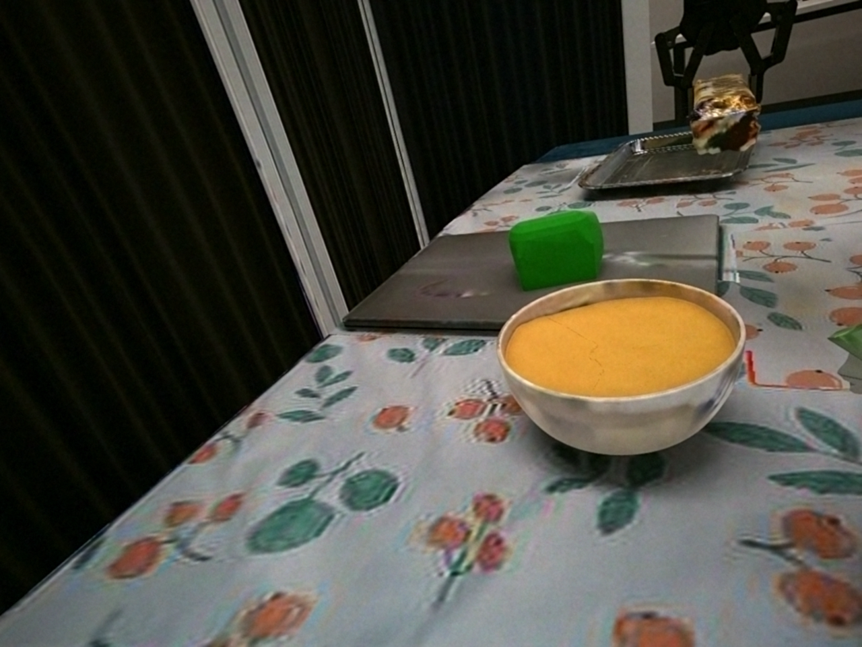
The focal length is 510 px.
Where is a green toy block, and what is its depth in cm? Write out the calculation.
Pixel: (536, 258)
Opposite edges: (512, 257), (603, 240)
Size in the image = √((603 − 512)² + (257 − 240)²) = 93 px
Actual size ≈ 7.6 cm
Depth = focal length × actual size ÷ size in the image = 510 × 7.6 ÷ 93 = 41.7 cm
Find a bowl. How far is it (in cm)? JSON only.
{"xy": [609, 420], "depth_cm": 21.8}
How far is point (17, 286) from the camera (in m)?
0.411
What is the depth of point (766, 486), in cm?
22.3
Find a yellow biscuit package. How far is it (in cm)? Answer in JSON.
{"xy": [718, 101], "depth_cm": 52.7}
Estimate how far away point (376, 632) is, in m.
0.208
